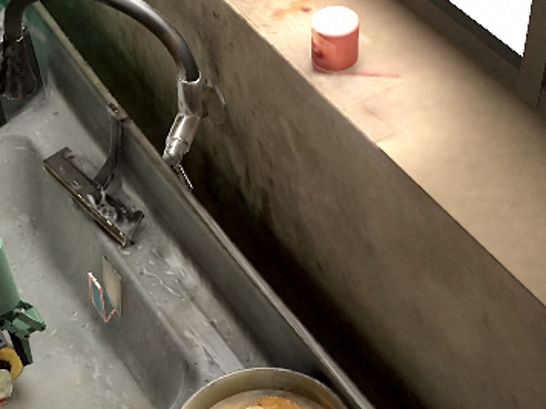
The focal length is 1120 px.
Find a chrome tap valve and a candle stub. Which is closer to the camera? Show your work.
Chrome tap valve: at (186, 124), depth ≈ 115.5 cm
Candle stub: at (333, 29), depth ≈ 93.4 cm
Compare the depths: 93.4 < 115.5
Answer: candle stub
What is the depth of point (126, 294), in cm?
125.9
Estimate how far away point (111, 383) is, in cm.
127.6
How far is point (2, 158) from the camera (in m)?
1.413
